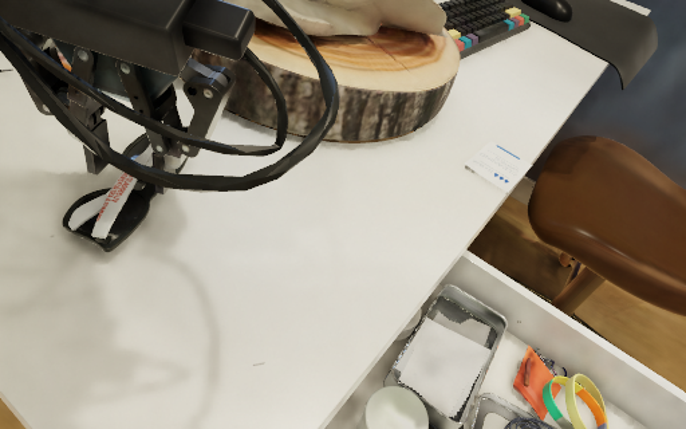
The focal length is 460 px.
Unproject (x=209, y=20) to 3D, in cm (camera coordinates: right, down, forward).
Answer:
(-5.0, -7.2, 17.3)

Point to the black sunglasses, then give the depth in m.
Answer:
(87, 216), 0.316 m

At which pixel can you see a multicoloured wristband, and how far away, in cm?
(550, 405), 45.9 cm

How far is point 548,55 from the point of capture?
0.805 m

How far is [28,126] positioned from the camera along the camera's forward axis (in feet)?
1.273

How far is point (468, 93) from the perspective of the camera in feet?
2.049

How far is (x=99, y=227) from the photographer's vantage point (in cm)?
30.4

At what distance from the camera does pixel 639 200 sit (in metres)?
1.028

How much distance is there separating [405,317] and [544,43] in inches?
28.04

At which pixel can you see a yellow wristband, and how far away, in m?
(578, 378), 0.490 m

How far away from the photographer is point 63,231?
323 mm

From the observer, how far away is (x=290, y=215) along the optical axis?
15.15 inches

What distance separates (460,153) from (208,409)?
0.371 meters

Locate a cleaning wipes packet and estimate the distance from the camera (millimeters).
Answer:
[505,172], 504 millimeters

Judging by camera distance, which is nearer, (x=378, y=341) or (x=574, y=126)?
(x=378, y=341)

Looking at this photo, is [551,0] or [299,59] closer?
[299,59]

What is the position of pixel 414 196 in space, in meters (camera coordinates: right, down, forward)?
(0.068, -0.017, 0.441)

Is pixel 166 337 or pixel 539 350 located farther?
pixel 539 350

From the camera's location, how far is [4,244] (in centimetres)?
30.6

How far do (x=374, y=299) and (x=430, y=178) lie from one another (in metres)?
0.171

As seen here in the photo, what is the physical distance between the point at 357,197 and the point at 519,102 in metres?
0.351
